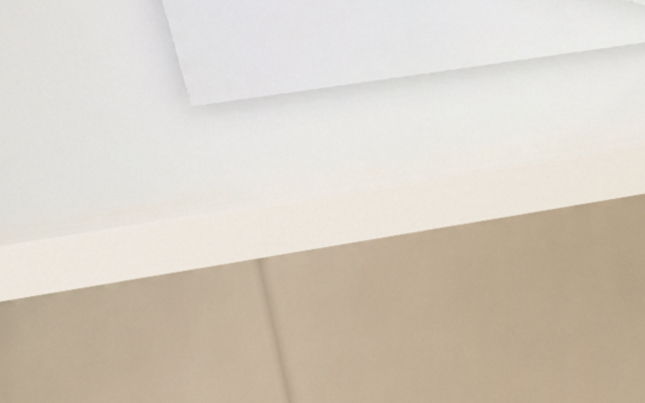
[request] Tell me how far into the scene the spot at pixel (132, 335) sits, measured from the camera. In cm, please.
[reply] 113.6
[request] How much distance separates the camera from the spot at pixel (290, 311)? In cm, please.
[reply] 115.3
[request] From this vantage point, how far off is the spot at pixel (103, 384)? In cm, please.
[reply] 112.6
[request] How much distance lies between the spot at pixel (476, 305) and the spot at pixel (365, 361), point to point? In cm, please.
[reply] 7.1
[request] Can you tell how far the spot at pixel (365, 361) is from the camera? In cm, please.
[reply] 115.1
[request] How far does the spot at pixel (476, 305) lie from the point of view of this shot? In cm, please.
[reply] 117.0
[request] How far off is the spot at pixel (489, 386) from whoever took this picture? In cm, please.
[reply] 115.7
